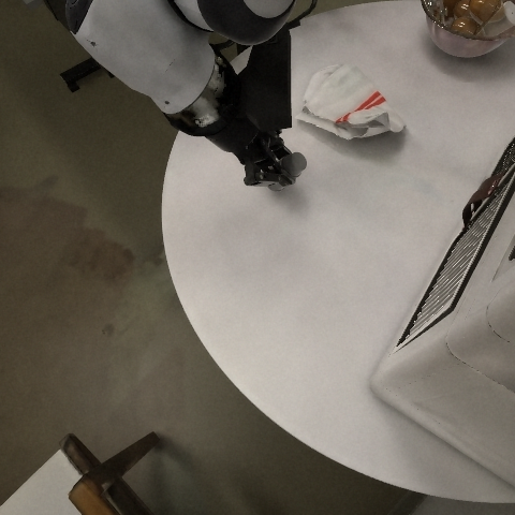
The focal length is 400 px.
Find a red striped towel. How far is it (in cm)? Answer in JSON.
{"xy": [328, 92], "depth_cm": 70.3}
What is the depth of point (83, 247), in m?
1.453
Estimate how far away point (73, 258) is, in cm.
143.7
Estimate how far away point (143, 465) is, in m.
1.169
